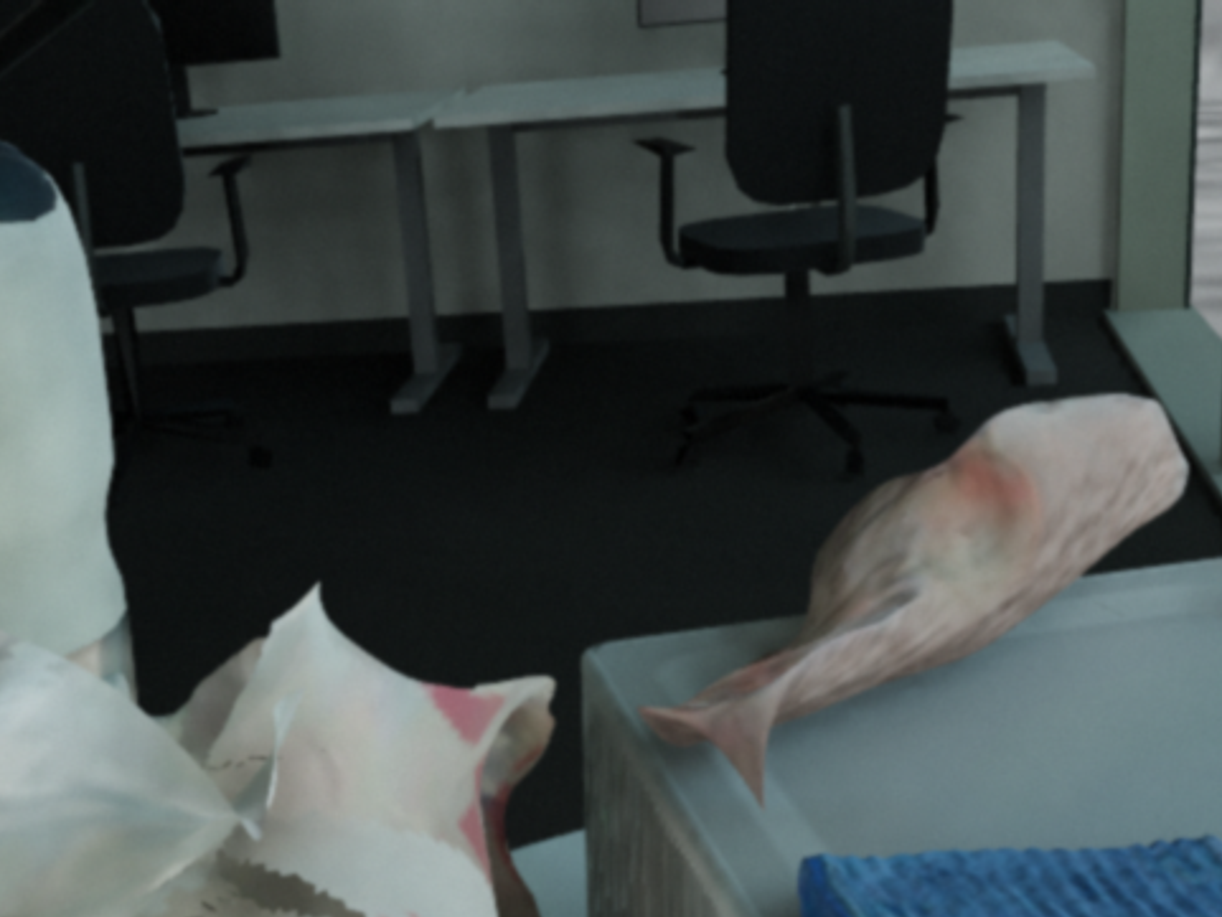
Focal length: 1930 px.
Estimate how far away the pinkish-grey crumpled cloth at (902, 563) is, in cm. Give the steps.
Actual size ≈ 6.6 cm
Endpoints: (858, 503), (969, 655)
Size in pixels = √((969 - 858)² + (655 - 503)²) = 188 px
Depth = focal length · actual size / size in pixels = 1930 · 6.6 / 188 = 67.8 cm
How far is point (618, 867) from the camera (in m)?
0.68
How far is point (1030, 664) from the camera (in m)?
0.68
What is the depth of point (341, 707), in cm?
52.0
